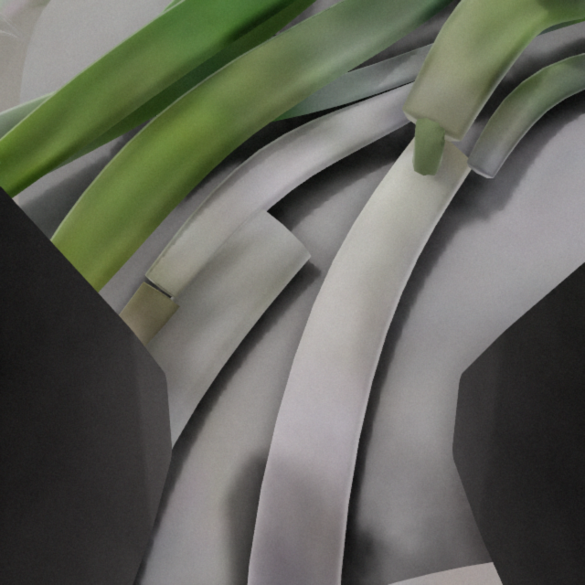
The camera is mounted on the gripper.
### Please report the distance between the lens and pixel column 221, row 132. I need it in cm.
10.9 centimetres.

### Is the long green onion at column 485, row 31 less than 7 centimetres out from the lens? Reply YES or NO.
NO.

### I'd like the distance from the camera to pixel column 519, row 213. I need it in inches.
4.4 inches.

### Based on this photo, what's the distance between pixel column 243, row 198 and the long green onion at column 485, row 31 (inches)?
1.7 inches.

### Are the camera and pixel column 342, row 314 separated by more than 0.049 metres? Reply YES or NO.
YES.

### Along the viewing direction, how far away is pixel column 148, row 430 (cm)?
7.3 centimetres.

